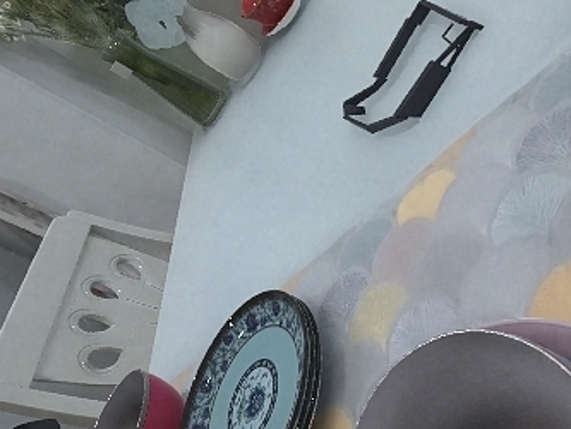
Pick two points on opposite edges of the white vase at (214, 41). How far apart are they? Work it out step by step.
Physical span ≈ 8.5 cm
Edges: (203, 61), (227, 20)
Apparent span = √((227 − 203)² + (61 − 20)²) = 48 px
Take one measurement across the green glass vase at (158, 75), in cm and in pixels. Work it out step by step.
Physical span ≈ 22.5 cm
Edges: (108, 45), (221, 113)
Apparent span = √((221 − 108)² + (113 − 45)²) = 132 px
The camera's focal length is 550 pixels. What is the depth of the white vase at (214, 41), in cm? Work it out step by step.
Distance = focal length × physical span ÷ apparent span = 550 × 8.5 ÷ 48 = 97.4 cm
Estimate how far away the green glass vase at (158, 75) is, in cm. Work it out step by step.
Distance = focal length × physical span ÷ apparent span = 550 × 22.5 ÷ 132 = 93.8 cm
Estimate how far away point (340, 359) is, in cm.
40.9
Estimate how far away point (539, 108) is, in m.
0.37
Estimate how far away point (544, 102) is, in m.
0.36
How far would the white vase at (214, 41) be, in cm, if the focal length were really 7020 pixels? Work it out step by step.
Distance = focal length × physical span ÷ apparent span = 7020 × 8.5 ÷ 48 = 1243.1 cm
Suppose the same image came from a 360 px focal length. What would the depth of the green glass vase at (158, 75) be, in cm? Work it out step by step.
Distance = focal length × physical span ÷ apparent span = 360 × 22.5 ÷ 132 = 61.4 cm
